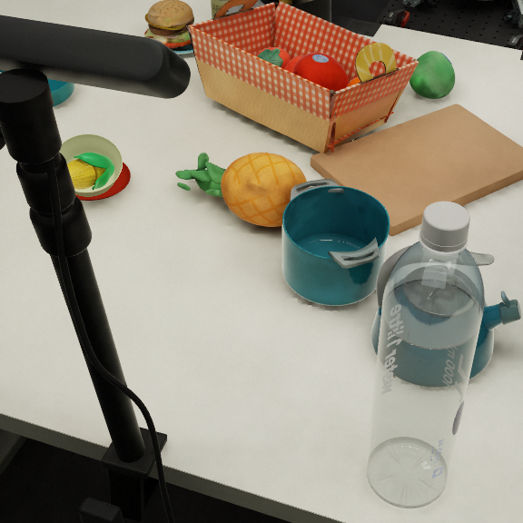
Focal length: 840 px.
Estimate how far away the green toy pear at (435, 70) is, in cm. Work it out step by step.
Real size ≈ 6.7 cm
Opposite edges: (426, 98), (441, 52)
Size in the image = √((441 − 426)² + (98 − 52)²) = 48 px
Depth = focal length × real size ÷ size in the image = 840 × 6.7 ÷ 48 = 117.2 cm
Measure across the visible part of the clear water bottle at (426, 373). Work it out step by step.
Real size ≈ 7.1 cm
Opposite edges: (375, 366), (469, 380)
Size in the image = √((469 − 375)² + (380 − 366)²) = 95 px
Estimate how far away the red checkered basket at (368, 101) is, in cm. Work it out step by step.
Real size ≈ 29.1 cm
Opposite edges: (196, 23), (390, 116)
Size in the image = √((390 − 196)² + (116 − 23)²) = 215 px
Depth = focal length × real size ÷ size in the image = 840 × 29.1 ÷ 215 = 113.7 cm
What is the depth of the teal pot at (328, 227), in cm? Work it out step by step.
Real size ≈ 13.5 cm
Opposite edges: (323, 305), (341, 186)
Size in the image = √((341 − 323)² + (305 − 186)²) = 120 px
Depth = focal length × real size ÷ size in the image = 840 × 13.5 ÷ 120 = 94.5 cm
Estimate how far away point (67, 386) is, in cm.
80.4
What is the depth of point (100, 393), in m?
0.663
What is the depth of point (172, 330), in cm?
86.6
